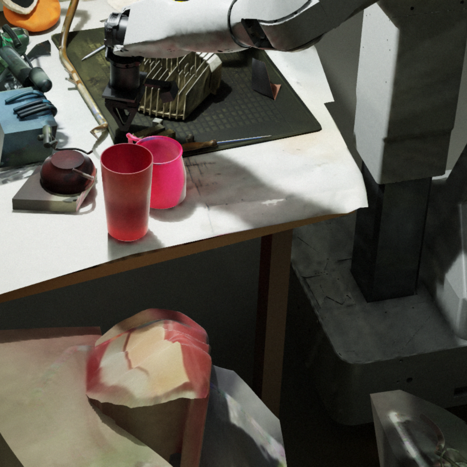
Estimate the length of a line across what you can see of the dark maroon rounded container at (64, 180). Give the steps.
Actual span ~ 11.5 cm
Edges: (35, 169), (89, 191)
Apparent span = sqrt((89 - 35)**2 + (191 - 169)**2) = 58 px
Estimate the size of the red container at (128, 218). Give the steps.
Actual span ~ 18.1 cm
Edges: (126, 143), (126, 241)
Apparent span = 241 - 143 = 98 px
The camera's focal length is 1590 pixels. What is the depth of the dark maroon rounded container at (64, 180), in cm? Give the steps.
Distance = focal length * actual span / apparent span = 1590 * 11.5 / 58 = 315.3 cm
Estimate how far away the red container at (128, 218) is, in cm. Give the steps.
Distance = focal length * actual span / apparent span = 1590 * 18.1 / 98 = 293.7 cm
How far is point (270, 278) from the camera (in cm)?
317.1
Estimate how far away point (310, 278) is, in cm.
364.5
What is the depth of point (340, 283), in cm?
363.1
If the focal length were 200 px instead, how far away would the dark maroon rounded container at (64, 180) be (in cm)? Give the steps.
Distance = focal length * actual span / apparent span = 200 * 11.5 / 58 = 39.7 cm
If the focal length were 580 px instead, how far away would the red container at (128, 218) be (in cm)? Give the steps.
Distance = focal length * actual span / apparent span = 580 * 18.1 / 98 = 107.1 cm
